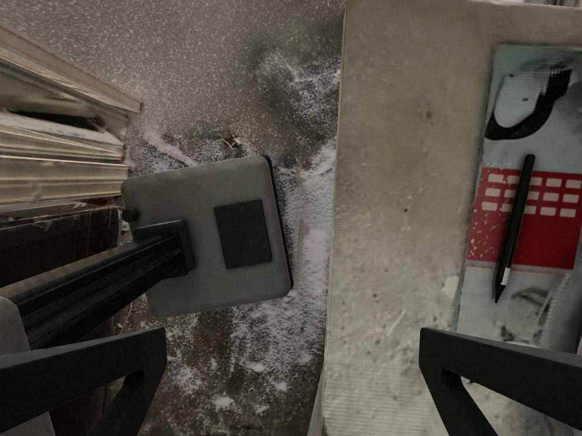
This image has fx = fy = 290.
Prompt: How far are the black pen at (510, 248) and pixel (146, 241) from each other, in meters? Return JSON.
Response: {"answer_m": 0.721}

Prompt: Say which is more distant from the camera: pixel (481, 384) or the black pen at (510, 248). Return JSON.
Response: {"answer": "black pen at (510, 248)"}

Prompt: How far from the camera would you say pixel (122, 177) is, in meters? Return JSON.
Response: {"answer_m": 1.032}

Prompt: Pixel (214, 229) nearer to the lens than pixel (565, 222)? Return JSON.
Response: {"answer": false}

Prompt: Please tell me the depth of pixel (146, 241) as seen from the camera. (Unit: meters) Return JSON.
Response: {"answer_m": 0.712}

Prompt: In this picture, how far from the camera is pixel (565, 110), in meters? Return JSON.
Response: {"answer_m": 0.238}

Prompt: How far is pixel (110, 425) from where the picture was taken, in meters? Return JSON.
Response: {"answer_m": 0.074}

